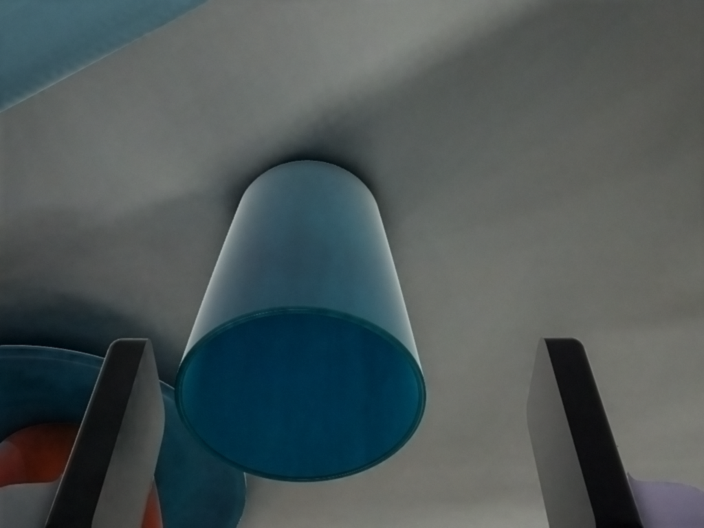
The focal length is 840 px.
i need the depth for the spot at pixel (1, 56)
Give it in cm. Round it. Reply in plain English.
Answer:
Measured from the camera, the spot at pixel (1, 56) is 5 cm away.
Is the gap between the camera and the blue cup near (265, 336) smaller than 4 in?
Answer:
No.
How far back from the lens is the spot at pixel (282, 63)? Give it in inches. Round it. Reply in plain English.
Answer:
The distance from the camera to the spot at pixel (282, 63) is 6 in.
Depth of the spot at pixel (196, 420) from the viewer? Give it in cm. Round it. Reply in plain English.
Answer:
Measured from the camera, the spot at pixel (196, 420) is 14 cm away.
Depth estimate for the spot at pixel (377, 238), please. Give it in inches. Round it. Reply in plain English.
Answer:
The spot at pixel (377, 238) lies at roughly 6 in from the camera.
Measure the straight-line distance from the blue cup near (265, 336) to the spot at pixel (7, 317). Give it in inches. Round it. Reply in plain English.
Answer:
The vector from the blue cup near (265, 336) to the spot at pixel (7, 317) has a length of 3 in.
